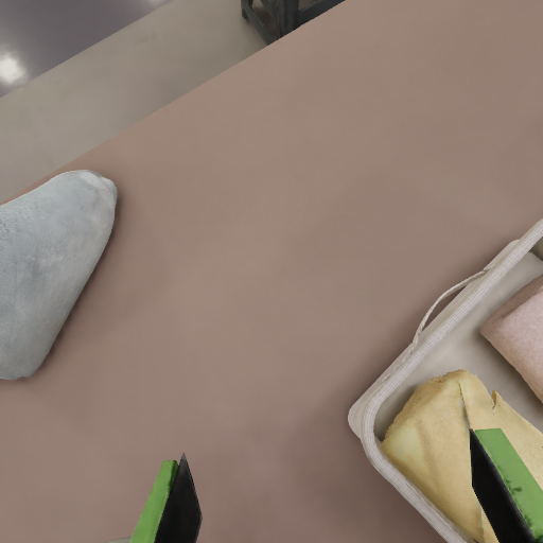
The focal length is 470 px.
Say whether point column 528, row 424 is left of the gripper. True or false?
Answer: false
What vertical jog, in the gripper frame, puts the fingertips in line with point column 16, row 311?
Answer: down by 2.6 cm
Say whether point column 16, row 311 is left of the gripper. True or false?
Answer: true
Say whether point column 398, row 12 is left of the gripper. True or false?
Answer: false
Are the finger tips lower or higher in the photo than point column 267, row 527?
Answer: higher
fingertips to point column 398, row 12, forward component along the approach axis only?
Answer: approx. 38.8 cm
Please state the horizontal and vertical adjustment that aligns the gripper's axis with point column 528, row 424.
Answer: right by 13.4 cm and down by 7.6 cm
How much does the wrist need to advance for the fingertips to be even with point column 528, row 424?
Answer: approx. 12.5 cm
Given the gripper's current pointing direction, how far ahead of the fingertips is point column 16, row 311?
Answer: approx. 16.9 cm
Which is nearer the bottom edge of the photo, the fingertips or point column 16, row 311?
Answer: the fingertips
